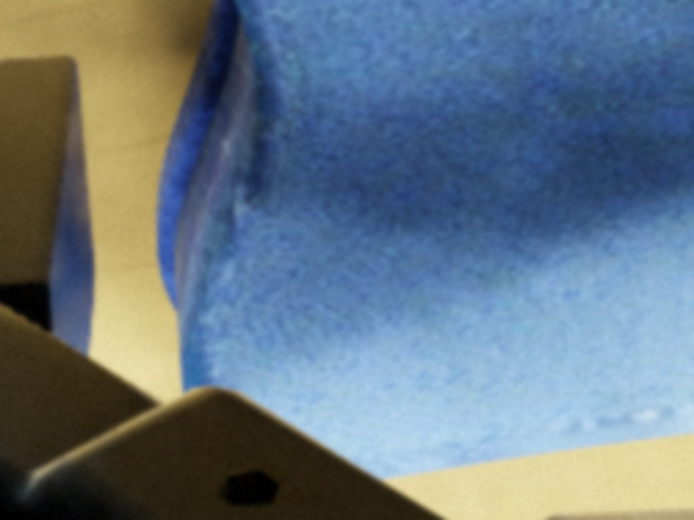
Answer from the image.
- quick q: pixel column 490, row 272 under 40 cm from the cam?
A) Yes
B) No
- A
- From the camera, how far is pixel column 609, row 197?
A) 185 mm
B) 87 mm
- A
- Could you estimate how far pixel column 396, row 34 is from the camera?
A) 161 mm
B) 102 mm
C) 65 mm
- A
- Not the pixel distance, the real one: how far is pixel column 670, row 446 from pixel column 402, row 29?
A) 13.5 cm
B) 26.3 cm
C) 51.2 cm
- A
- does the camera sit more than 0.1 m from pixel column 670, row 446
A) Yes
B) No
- A
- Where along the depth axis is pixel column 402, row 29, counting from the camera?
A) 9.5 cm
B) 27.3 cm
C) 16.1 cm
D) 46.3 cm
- C
